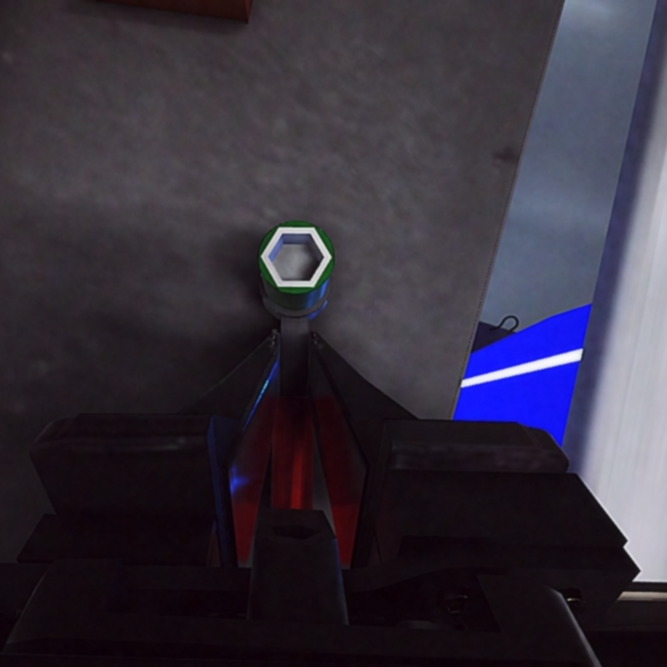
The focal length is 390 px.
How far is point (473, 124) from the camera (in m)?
0.156
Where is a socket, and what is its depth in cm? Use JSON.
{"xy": [288, 266], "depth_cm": 11.9}
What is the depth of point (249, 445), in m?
0.086
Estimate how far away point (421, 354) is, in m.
0.144
